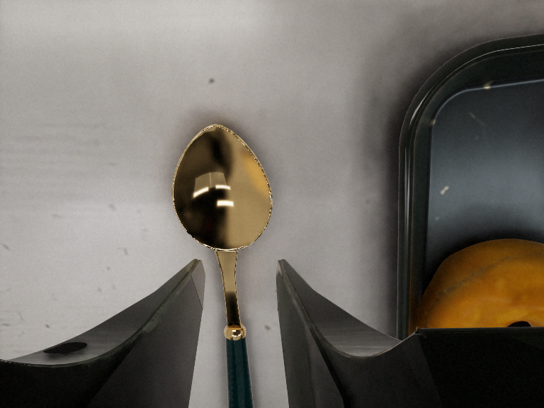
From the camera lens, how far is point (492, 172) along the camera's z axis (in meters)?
0.176

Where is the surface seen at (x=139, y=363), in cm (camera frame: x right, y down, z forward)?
(-2.7, 3.3, 8.3)

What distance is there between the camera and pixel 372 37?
15.4 cm

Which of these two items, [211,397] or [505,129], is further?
[211,397]

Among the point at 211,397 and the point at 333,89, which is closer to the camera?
the point at 333,89

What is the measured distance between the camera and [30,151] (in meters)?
0.168

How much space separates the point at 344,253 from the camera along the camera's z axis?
0.195m

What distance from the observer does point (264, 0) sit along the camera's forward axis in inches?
5.81

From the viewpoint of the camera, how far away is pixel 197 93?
6.33 inches

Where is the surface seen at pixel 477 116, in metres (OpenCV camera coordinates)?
(0.084, -0.036, 0.165)

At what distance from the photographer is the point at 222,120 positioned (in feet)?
0.543

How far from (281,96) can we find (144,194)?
73mm

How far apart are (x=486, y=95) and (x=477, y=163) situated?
2.9 centimetres

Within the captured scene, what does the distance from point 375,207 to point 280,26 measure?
0.088 m

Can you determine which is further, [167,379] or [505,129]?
[505,129]

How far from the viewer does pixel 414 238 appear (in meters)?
0.171

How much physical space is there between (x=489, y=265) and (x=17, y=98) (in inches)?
8.00
